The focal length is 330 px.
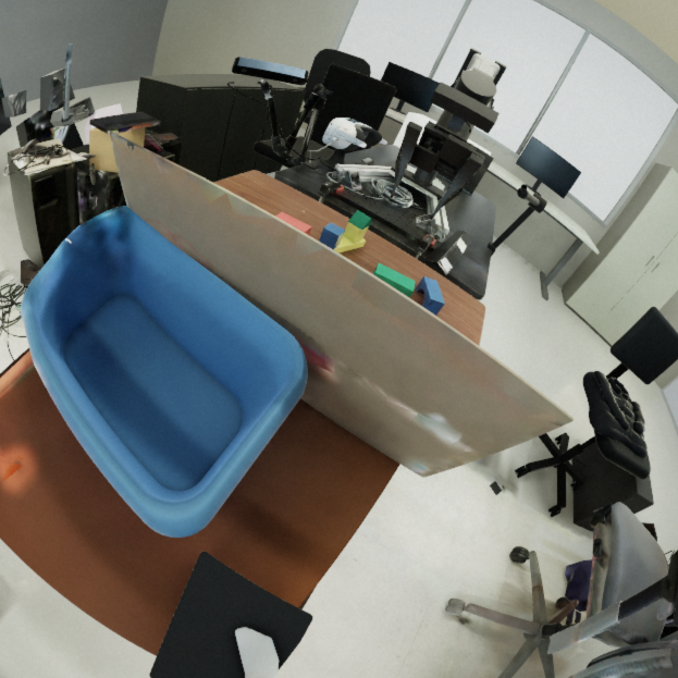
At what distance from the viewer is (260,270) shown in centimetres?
32.6

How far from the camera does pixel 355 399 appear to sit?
41.4cm

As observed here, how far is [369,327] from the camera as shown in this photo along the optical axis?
298 millimetres

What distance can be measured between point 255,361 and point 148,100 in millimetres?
1966

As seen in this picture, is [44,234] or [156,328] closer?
[156,328]

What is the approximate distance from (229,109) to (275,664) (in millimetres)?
2211

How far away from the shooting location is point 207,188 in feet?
0.905

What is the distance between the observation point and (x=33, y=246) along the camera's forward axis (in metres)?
0.981

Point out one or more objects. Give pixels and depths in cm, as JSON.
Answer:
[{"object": "black chair", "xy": [641, 357], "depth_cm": 107.9}, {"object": "grey chair", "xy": [632, 556], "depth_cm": 50.8}, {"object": "blue arch block", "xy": [431, 287], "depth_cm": 53.0}, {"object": "blue tub", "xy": [165, 399], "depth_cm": 41.9}, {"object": "black box", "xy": [251, 641], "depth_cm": 17.3}, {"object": "cardboard backdrop", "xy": [391, 357], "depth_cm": 31.2}]

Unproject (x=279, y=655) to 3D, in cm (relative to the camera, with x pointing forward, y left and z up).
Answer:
(17.6, 4.7, -25.2)

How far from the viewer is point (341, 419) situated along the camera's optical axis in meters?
0.482

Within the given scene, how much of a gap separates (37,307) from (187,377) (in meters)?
0.249

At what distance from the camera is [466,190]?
4.258 feet

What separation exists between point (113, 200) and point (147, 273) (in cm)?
101.0

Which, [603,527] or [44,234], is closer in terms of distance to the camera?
[603,527]

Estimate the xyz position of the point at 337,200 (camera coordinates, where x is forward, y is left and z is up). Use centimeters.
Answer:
(76.4, 0.2, 33.7)

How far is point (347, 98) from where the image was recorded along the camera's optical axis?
1611mm

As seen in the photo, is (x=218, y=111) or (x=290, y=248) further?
(x=218, y=111)
